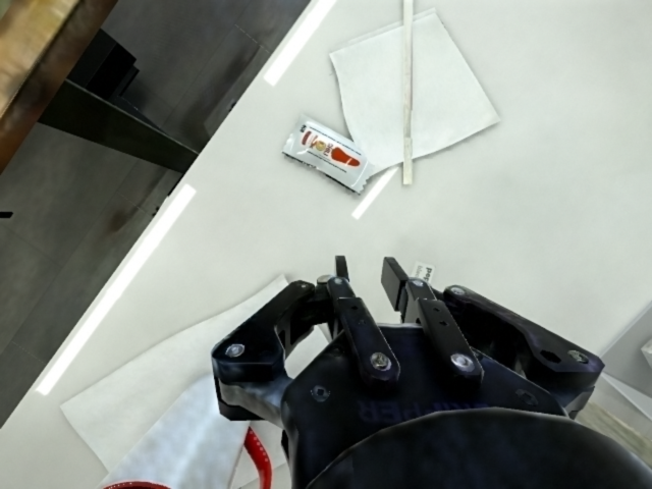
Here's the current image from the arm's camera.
The distance between the lens and the stir stick seen at (409, 126) is 23 centimeters.
Looking through the camera, the small white red packet seen at (317, 148) is about 22 centimeters away.
The vector from the spot at (205, 80) to the stir stick seen at (409, 126) has a length of 119 centimeters.
The camera depth at the spot at (205, 80) is 103 centimeters.
From the viewpoint of this photo, the spot at (553, 28) is 22 centimeters away.
The distance from the camera to the spot at (234, 287) comes out to 24 centimeters.
In this image, the depth of the spot at (249, 186) is roughly 23 centimeters.
